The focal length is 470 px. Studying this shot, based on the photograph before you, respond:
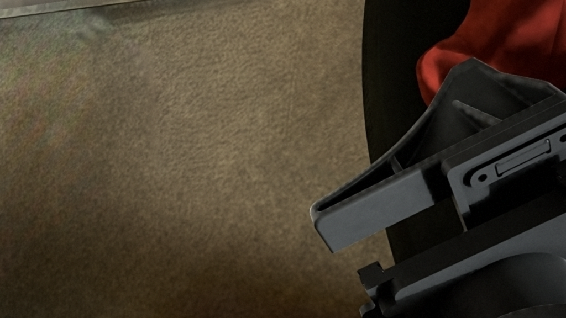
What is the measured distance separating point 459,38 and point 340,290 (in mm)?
582

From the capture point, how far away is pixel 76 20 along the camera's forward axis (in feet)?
4.088

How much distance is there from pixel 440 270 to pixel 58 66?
1.256 meters

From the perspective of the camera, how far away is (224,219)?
35.70 inches

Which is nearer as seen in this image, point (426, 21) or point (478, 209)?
point (478, 209)

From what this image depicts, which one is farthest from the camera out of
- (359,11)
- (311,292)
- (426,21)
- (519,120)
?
(359,11)

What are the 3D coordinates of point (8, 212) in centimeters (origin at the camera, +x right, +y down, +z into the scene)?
(-65.0, 12.8, 112.0)

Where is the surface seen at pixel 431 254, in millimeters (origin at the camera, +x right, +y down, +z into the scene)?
(54, 34, 171)

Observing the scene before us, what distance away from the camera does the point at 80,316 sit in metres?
0.958

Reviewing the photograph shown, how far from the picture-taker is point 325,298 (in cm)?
79.2

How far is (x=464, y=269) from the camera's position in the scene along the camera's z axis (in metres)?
0.167

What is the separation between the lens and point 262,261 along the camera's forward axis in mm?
852

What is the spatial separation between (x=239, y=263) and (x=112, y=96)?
1.735 feet

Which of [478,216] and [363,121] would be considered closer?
[478,216]

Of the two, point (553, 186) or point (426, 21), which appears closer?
point (553, 186)

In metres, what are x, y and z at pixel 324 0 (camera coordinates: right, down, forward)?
(0.085, -0.327, 0.979)

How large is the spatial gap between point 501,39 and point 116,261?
0.887 meters

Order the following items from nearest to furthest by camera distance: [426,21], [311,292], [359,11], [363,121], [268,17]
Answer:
[426,21] → [311,292] → [363,121] → [359,11] → [268,17]

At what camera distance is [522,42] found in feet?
0.839

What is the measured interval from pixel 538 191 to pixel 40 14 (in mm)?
1427

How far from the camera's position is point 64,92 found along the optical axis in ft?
3.865

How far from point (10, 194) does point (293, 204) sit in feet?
2.384

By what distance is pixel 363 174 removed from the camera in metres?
0.183
